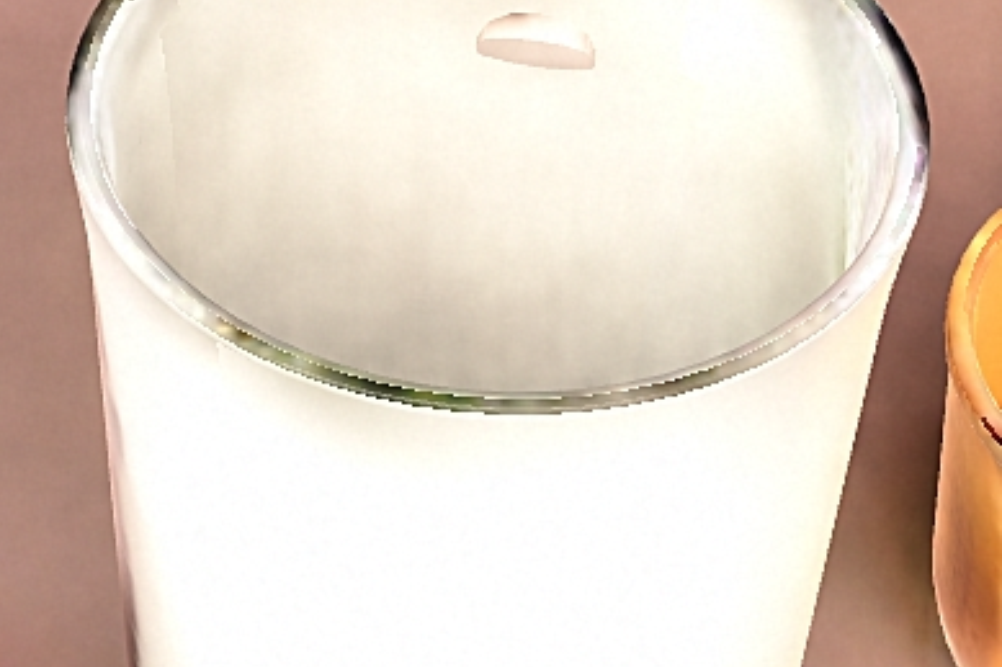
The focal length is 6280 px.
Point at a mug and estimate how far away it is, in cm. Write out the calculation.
Position in the image: (374, 547)
Edges: (95, 308), (839, 502)
Size in the image = √((839 - 95)² + (502 - 308)²) = 769 px
True size ≈ 7.9 cm
Depth = focal length · true size / size in the image = 6280 · 7.9 / 769 = 64.5 cm
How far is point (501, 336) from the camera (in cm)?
70.3
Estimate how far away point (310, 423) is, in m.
0.61
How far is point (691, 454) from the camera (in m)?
0.61
